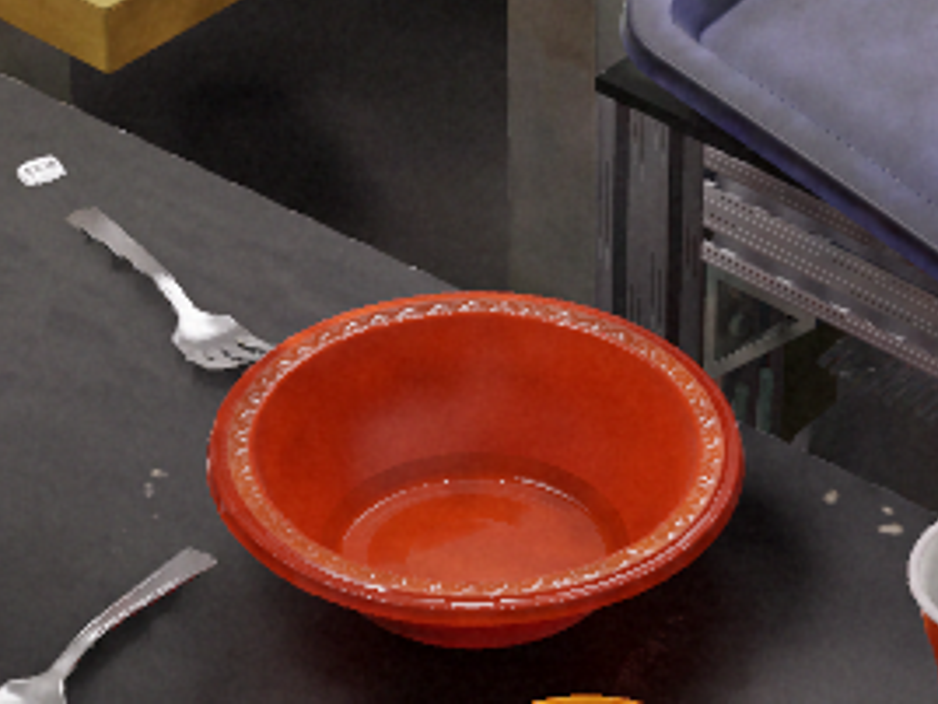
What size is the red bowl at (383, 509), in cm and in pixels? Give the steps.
Actual span ≈ 17.7 cm
Edges: (206, 469), (744, 469)
Span in the image = 744 − 206 = 538 px
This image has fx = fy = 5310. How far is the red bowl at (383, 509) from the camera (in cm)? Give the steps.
Depth = focal length × actual span / span in the image = 5310 × 17.7 / 538 = 174.7 cm
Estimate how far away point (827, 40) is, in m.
1.83
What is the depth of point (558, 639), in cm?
175.3
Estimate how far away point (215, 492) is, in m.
1.75
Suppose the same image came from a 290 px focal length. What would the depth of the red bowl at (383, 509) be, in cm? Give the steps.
Depth = focal length × actual span / span in the image = 290 × 17.7 / 538 = 9.5 cm
